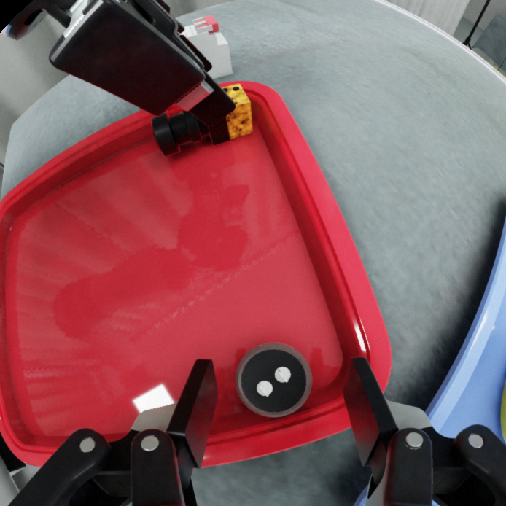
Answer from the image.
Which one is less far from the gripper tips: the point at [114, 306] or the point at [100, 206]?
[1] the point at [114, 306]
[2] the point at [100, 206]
[1]
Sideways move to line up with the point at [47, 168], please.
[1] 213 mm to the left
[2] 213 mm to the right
[1]
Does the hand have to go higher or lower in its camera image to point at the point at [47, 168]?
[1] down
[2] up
[2]
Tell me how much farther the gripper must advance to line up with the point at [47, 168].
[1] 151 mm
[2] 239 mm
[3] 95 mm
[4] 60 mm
[3]
